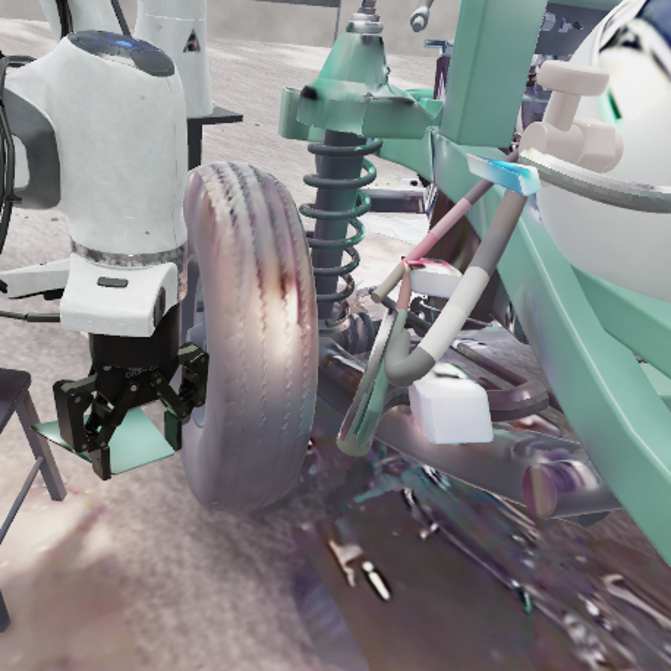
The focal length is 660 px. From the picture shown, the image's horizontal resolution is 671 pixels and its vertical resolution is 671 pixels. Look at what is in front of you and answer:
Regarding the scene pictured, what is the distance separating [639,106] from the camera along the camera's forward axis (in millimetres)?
486

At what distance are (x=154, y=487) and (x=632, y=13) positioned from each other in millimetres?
723

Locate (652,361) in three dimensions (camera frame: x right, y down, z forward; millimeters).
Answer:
(233, 21, 509)

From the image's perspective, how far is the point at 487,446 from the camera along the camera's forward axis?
597mm

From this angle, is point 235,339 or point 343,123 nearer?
point 235,339

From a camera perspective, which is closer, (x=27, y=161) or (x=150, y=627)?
(x=27, y=161)

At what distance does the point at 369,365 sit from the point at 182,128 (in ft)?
0.69

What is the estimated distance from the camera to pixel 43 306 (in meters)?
1.29

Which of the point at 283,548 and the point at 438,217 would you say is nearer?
the point at 283,548

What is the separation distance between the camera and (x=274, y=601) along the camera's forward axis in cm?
73.5

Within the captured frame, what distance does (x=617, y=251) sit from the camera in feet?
1.72

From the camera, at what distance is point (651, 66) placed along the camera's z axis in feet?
1.59

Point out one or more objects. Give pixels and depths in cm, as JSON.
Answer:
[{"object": "tube", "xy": [482, 270], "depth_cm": 49.2}]

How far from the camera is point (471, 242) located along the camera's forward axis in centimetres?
92.5

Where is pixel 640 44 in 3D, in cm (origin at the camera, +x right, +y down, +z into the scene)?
(20.5, -19.3, 49.6)

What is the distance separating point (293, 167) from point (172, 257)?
6.611 feet

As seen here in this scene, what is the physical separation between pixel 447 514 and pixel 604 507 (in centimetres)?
41.2

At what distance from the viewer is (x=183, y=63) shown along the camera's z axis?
1.14 m
